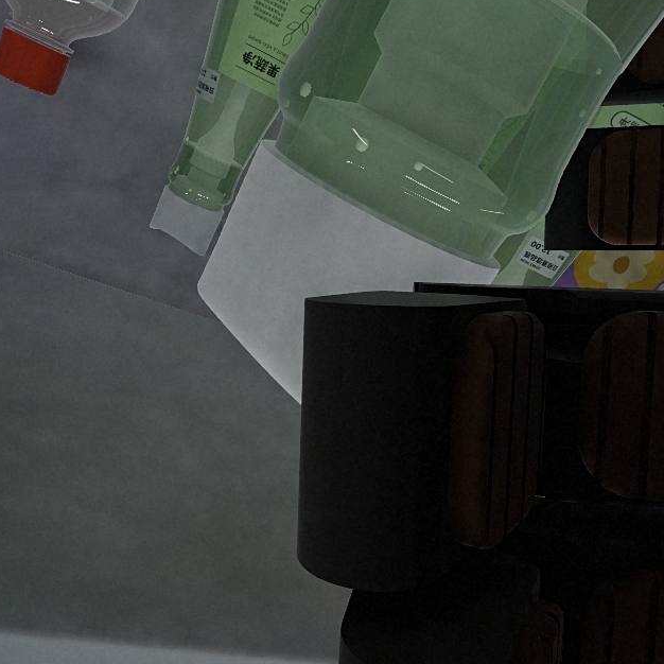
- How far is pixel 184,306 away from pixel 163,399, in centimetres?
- 19.6 cm
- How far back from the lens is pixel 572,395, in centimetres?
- 6.5 cm
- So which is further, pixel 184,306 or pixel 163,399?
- pixel 184,306
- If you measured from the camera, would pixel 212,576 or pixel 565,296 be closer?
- pixel 565,296
